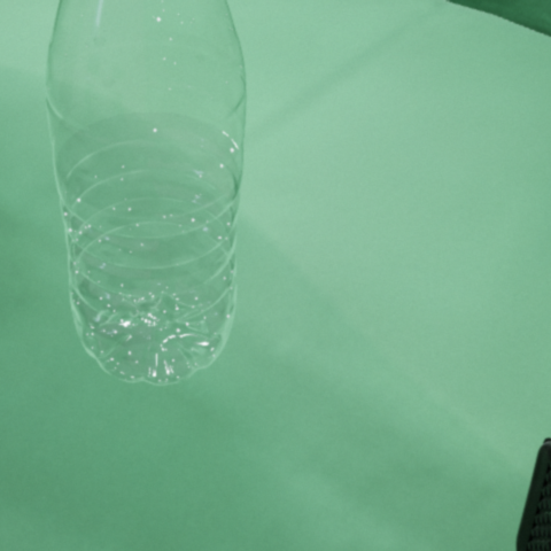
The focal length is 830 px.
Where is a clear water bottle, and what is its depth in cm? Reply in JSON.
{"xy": [146, 279], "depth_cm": 26.0}
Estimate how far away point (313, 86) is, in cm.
46.0
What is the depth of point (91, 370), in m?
0.308
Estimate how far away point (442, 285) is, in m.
0.343
